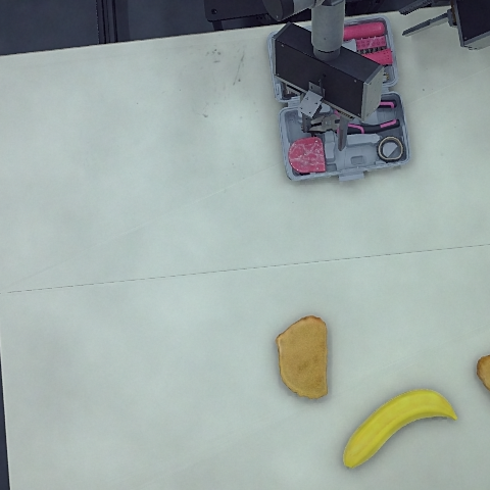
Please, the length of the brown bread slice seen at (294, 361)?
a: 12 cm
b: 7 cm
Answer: a
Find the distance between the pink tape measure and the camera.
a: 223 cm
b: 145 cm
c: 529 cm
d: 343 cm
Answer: b
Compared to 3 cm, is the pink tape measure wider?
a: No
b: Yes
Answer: b
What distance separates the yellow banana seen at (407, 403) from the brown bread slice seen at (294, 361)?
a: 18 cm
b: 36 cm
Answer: a
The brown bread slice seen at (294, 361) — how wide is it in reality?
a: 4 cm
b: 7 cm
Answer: b
